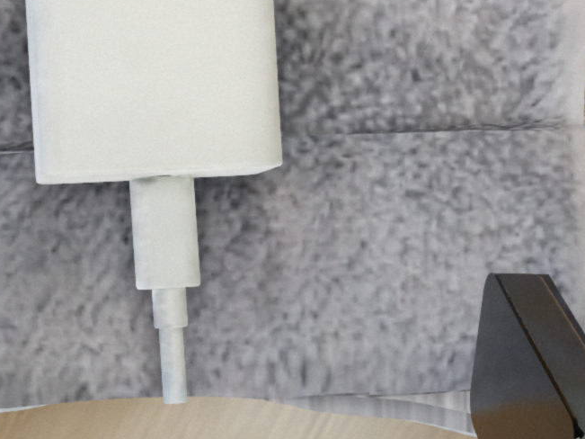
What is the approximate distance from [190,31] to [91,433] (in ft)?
0.38

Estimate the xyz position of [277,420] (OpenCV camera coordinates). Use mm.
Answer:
(-3, 44, 269)

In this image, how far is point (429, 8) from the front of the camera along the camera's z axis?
0.22 meters

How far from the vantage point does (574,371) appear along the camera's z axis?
0.13m

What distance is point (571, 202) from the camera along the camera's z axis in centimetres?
21.4

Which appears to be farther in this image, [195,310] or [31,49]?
[195,310]

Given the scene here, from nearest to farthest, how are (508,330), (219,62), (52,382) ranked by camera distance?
(508,330) < (219,62) < (52,382)

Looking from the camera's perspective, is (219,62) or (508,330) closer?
(508,330)

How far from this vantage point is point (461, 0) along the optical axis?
0.22m

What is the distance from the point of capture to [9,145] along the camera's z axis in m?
0.21

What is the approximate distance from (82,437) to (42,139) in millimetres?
105

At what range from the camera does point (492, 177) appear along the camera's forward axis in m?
0.21

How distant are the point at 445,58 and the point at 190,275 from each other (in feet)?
0.20

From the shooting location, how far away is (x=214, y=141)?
18.6cm

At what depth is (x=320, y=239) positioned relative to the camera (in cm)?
21.2

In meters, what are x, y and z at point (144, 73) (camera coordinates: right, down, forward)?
(-0.022, -0.022, 0.183)

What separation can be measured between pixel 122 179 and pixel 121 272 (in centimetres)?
2.1
